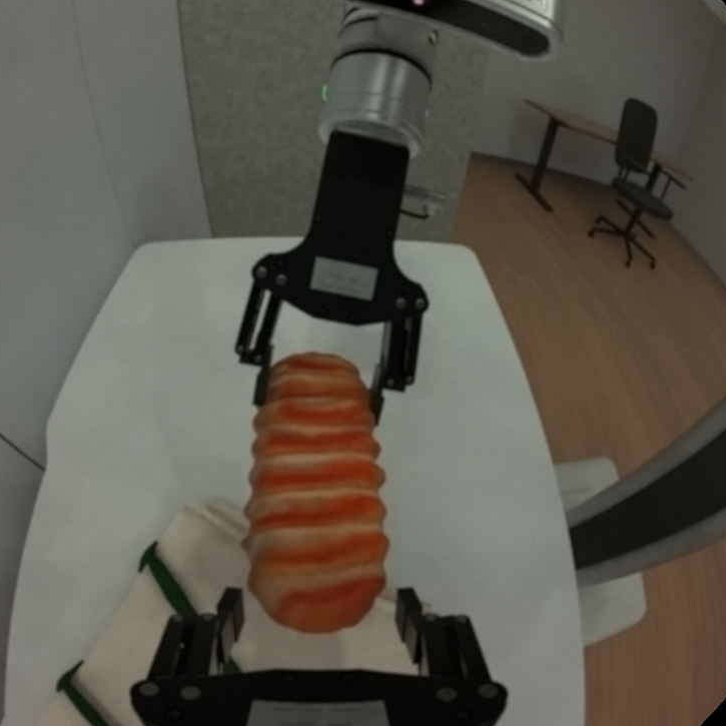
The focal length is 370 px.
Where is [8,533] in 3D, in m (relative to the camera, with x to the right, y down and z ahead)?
(-0.375, 0.194, 0.231)

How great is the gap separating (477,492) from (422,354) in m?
0.18

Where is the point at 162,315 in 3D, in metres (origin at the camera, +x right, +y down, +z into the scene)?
(-0.273, -0.064, 0.447)

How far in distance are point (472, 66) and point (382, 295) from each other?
3.302ft

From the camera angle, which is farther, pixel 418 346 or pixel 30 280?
pixel 30 280

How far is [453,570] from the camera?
0.29 meters

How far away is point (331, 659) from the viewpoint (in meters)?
0.20

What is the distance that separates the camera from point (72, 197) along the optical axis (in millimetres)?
341

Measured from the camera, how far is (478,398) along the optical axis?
0.41 metres

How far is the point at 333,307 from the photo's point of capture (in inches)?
6.96

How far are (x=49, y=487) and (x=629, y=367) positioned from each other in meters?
2.08

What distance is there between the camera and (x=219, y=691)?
0.06 metres

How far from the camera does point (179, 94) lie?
57.1 cm

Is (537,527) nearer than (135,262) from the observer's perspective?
Yes

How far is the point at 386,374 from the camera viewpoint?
7.51 inches

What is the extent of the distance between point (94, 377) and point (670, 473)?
795 millimetres

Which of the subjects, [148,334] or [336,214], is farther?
[148,334]

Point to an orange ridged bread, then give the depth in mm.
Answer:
(306, 483), 157 mm
